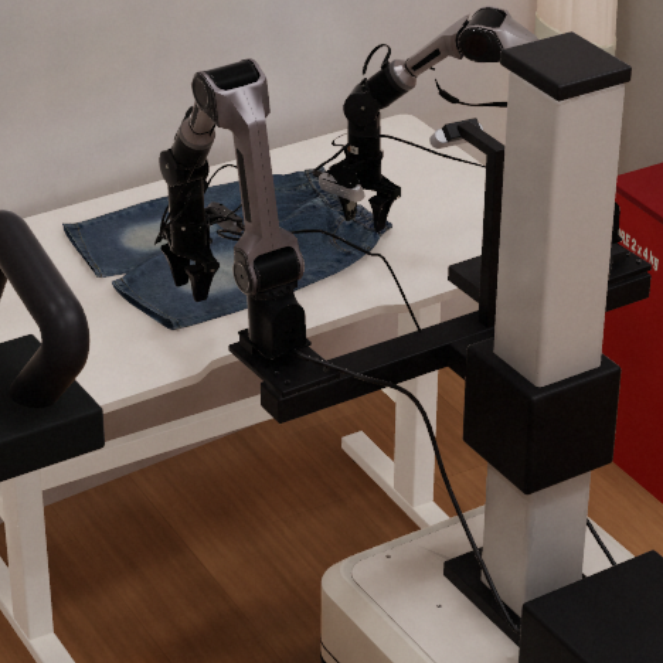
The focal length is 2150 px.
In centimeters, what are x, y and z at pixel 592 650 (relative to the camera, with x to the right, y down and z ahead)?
(38.5, 47.1, 316.2)

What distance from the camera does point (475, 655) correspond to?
338.9cm

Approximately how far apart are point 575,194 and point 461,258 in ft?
2.547

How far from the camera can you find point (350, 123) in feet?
11.902

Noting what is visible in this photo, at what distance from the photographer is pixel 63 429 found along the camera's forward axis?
2.558 meters

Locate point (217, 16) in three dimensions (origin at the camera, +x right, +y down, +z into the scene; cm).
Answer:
(-21.1, -58.4, 399.8)

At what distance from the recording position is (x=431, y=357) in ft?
11.088

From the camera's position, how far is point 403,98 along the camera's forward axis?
436.7cm

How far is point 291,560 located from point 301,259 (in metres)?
1.123

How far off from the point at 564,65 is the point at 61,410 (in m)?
0.881

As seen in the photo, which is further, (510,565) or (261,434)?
(261,434)

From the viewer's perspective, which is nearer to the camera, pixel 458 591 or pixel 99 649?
pixel 458 591

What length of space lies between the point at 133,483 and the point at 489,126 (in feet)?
3.472

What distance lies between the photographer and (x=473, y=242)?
3.838 meters

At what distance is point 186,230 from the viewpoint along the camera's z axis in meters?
3.457

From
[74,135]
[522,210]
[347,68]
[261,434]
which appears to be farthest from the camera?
[261,434]

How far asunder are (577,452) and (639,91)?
139.0cm

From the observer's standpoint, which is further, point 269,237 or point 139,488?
point 139,488

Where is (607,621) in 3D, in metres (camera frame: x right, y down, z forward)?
(0.414, 0.435, 3.219)

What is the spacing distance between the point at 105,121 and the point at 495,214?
3.105 feet

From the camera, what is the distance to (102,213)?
392.0 cm

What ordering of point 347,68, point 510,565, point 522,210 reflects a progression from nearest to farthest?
1. point 522,210
2. point 510,565
3. point 347,68

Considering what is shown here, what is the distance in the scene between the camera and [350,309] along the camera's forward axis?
11.955 feet
